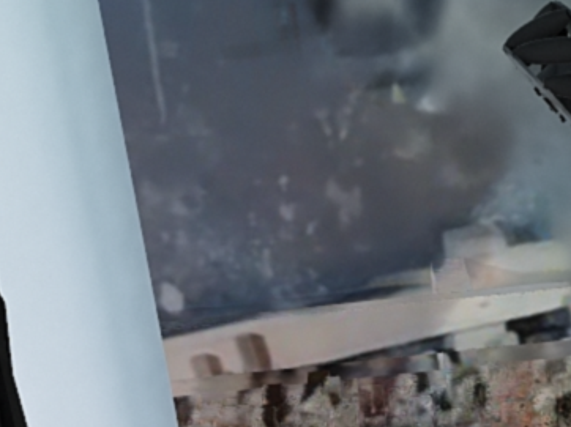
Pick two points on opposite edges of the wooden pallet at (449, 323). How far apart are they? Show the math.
True size ~ 15.9 cm
Endpoints: (437, 260), (459, 373)
Size in the image = sqrt((459 - 437)**2 + (373 - 260)**2) = 115 px
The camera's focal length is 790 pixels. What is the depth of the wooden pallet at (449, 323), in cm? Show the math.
Depth = focal length * true size / size in the image = 790 * 15.9 / 115 = 109.2 cm
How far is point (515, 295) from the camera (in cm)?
98.9
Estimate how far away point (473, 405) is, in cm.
97.9
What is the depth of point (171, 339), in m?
1.007
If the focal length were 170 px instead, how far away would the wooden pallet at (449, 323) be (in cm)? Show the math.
Depth = focal length * true size / size in the image = 170 * 15.9 / 115 = 23.5 cm
